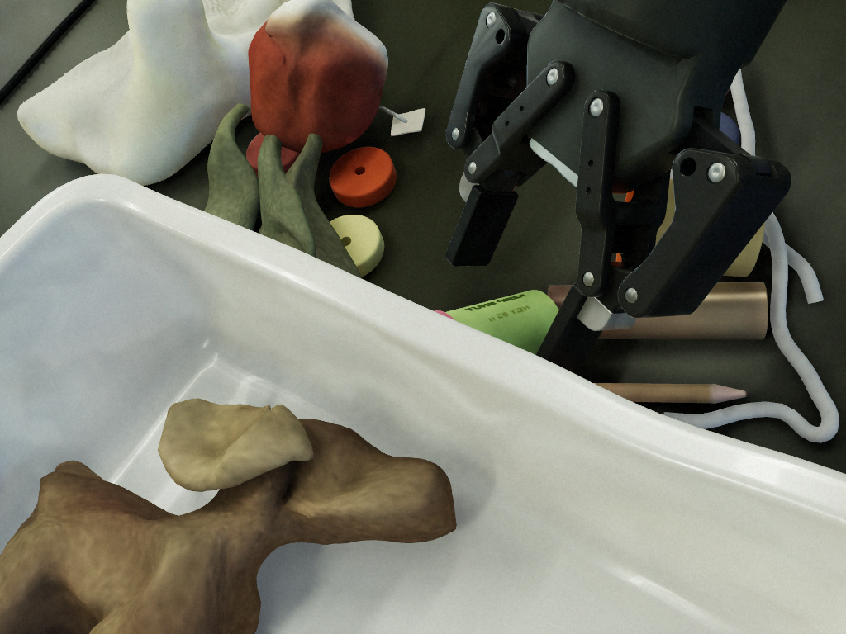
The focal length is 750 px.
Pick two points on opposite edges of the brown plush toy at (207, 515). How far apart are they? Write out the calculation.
Real size ≈ 17.0 cm
Endpoints: (30, 515), (455, 515)
Size in pixels = 455 - 30 = 425 px
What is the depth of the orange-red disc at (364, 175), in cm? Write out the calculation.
Real size ≈ 3.6 cm
Endpoints: (333, 191), (392, 162)
Size in pixels = √((392 - 333)² + (191 - 162)²) = 66 px
Depth = focal length · real size / size in pixels = 750 · 3.6 / 66 = 40.9 cm
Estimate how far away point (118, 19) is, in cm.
57.3
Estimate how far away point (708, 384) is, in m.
0.311
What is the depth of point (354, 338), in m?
0.280
